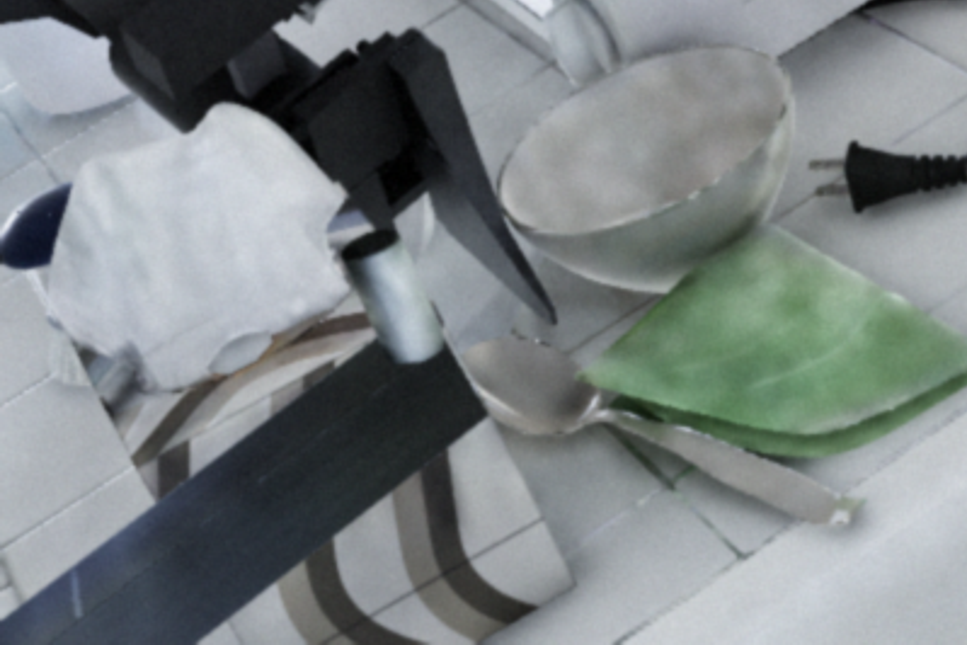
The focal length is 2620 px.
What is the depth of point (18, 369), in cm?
121.9
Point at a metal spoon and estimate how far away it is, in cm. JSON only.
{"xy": [531, 386], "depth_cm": 102.7}
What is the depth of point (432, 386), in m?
0.624
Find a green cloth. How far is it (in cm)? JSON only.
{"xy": [820, 340], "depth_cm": 96.4}
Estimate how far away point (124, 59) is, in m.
1.074
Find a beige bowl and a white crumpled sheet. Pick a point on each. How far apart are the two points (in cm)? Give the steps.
Beige bowl: pixel (674, 197), depth ≈ 109.6 cm
White crumpled sheet: pixel (224, 272), depth ≈ 86.5 cm
Offset across the image ≈ 15.7 cm
Depth offset = 109.6 - 86.5 = 23.1 cm
Total distance = sqrt(offset across the image^2 + depth offset^2) = sqrt(15.7^2 + 23.1^2) = 27.9 cm
